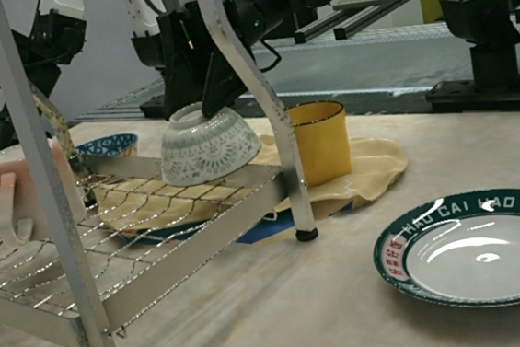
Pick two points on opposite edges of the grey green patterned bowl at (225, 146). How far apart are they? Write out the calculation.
Real size ≈ 10.3 cm
Edges: (160, 156), (250, 126)
Apparent size = sqrt((250 - 160)^2 + (156 - 126)^2) = 95 px
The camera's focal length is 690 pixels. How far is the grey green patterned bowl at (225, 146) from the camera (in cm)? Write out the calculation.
Distance = focal length * real size / apparent size = 690 * 10.3 / 95 = 74.8 cm
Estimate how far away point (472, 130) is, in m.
0.911
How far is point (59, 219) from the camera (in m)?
0.478
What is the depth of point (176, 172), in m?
0.728
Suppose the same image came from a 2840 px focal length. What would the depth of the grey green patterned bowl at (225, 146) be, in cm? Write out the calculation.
Distance = focal length * real size / apparent size = 2840 * 10.3 / 95 = 307.9 cm
